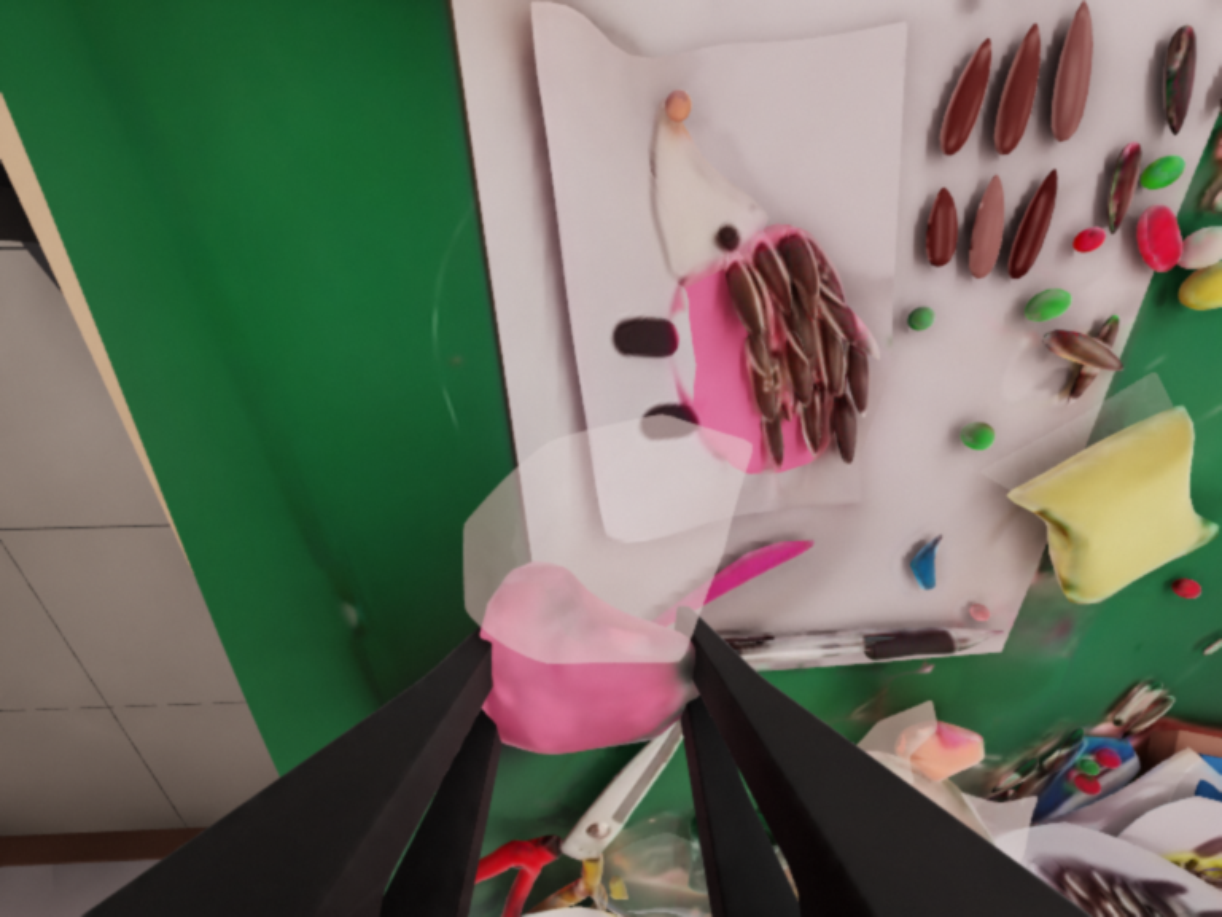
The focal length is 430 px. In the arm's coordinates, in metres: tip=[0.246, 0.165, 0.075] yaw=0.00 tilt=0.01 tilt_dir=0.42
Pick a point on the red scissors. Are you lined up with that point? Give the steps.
Red scissors: at (614, 817)
Spot straight below the gripper: (595, 506)
Offset right in the image ≈ 0.013 m
Offset up in the image ≈ -0.168 m
Image right, in the arm's axes = (cos(yaw), sin(yaw)) = (cos(0.00), sin(0.00)) = (1.000, 0.000)
Image up, in the arm's axes = (-sin(yaw), cos(yaw)) = (0.000, 1.000)
Move = offset right × image right + offset up × image up = 0.013 × (1.000, 0.000) + (-0.168) × (0.000, 1.000) = (0.013, -0.168) m
New position = tip + move = (0.246, 0.165) + (0.013, -0.168) = (0.259, -0.003) m
Length of the move = √(0.013² + (-0.168)²) = 0.169 m
Lined up (within 0.02 m)? 0.169 ≥ 0.02, so no
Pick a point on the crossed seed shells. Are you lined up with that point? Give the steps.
Crossed seed shells: at (1100, 354)
Spot straight below the gripper: (595, 506)
Offset right in the image ≈ 0.163 m
Offset up in the image ≈ 0.063 m
Image right, in the arm's axes = (cos(yaw), sin(yaw)) = (cos(0.00), sin(0.00)) = (1.000, 0.000)
Image up, in the arm's axes = (-sin(yaw), cos(yaw)) = (0.000, 1.000)
Move = offset right × image right + offset up × image up = 0.163 × (1.000, 0.000) + 0.063 × (0.000, 1.000) = (0.163, 0.063) m
New position = tip + move = (0.246, 0.165) + (0.163, 0.063) = (0.409, 0.228) m
Length of the move = √(0.163² + 0.063²) = 0.175 m
Lined up (within 0.02 m)? 0.175 ≥ 0.02, so no
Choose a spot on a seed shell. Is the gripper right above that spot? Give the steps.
Seed shell: at (974, 75)
Spot straight below the gripper: (595, 506)
Offset right in the image ≈ 0.097 m
Offset up in the image ≈ 0.133 m
Image right, in the arm's axes = (cos(yaw), sin(yaw)) = (cos(0.00), sin(0.00)) = (1.000, 0.000)
Image up, in the arm's axes = (-sin(yaw), cos(yaw)) = (0.000, 1.000)
Move = offset right × image right + offset up × image up = 0.097 × (1.000, 0.000) + 0.133 × (0.000, 1.000) = (0.097, 0.133) m
New position = tip + move = (0.246, 0.165) + (0.097, 0.133) = (0.343, 0.298) m
Length of the move = √(0.097² + 0.133²) = 0.165 m
Lined up (within 0.02 m)? 0.165 ≥ 0.02, so no
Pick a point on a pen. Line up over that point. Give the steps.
Pen: at (950, 642)
Spot straight below the gripper: (595, 506)
Offset right in the image ≈ 0.153 m
Offset up in the image ≈ -0.058 m
Image right, in the arm's axes = (cos(yaw), sin(yaw)) = (cos(0.00), sin(0.00)) = (1.000, 0.000)
Image up, in the arm's axes = (-sin(yaw), cos(yaw)) = (0.000, 1.000)
Move = offset right × image right + offset up × image up = 0.153 × (1.000, 0.000) + (-0.058) × (0.000, 1.000) = (0.153, -0.058) m
New position = tip + move = (0.246, 0.165) + (0.153, -0.058) = (0.399, 0.107) m
Length of the move = √(0.153² + (-0.058)²) = 0.164 m
Lined up to begin with (within 0.02 m)? 0.164 ≥ 0.02, so no
